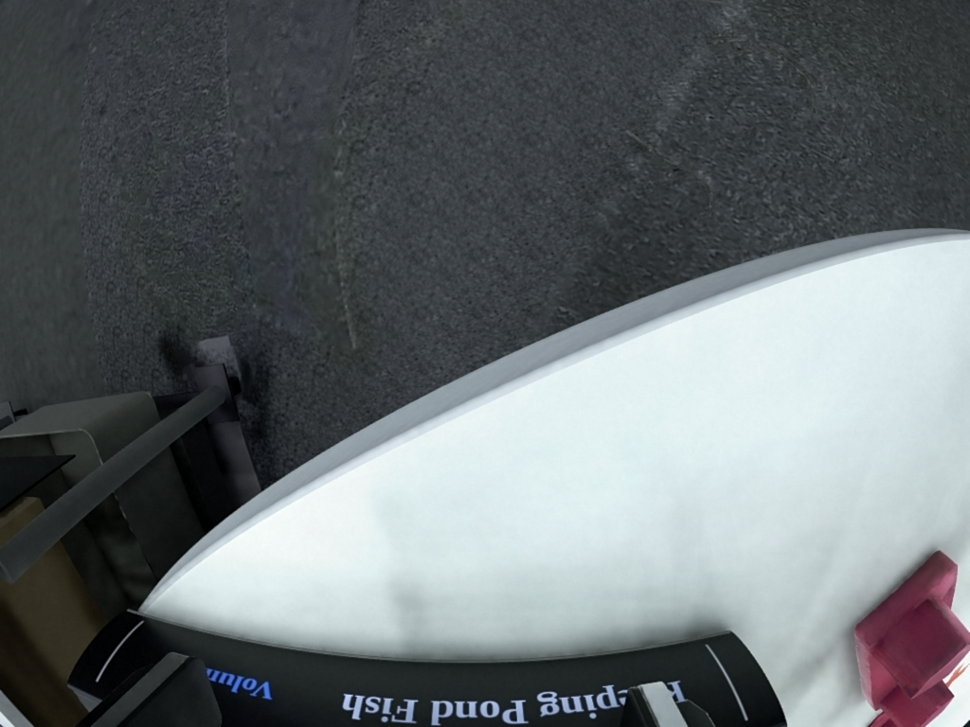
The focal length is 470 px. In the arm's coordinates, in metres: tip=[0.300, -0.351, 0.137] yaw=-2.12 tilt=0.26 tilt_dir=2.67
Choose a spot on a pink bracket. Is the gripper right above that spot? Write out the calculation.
Pink bracket: at (914, 619)
Spot straight below the gripper: (426, 567)
Error right in the image ≈ 0.210 m
Error up in the image ≈ -0.054 m
Image right, in the arm's axes = (cos(yaw), sin(yaw)) = (cos(-2.12), sin(-2.12)) = (-0.522, -0.853)
Image up, in the arm's axes = (-sin(yaw), cos(yaw)) = (0.853, -0.522)
Move = error right × image right + error up × image up = 0.210 × (-0.522, -0.853) + (-0.054) × (0.853, -0.522) = (-0.156, -0.151) m
New position = tip + move = (0.300, -0.351) + (-0.156, -0.151) = (0.144, -0.502) m
Length of the move = √((-0.156)² + (-0.151)²) = 0.217 m
Lined up (within 0.02 m)? 0.217 ≥ 0.02, so no
